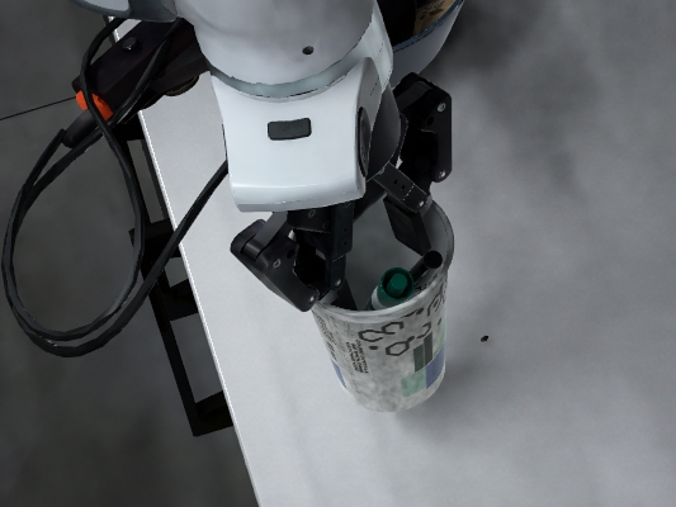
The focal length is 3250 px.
Prompt: Depth to the spot at pixel (598,176), please. Reply in plain English.
Response: Looks like 1.94 metres.

Prompt: Can you tell me whether the spot at pixel (198,62) or the spot at pixel (492,298) is closer to the camera? Reply in plain English.
Response: The spot at pixel (198,62) is closer to the camera.

Prompt: depth check: the spot at pixel (69,243) vs the spot at pixel (608,86), which is farther
Reply in plain English.
Response: The more distant is the spot at pixel (69,243).

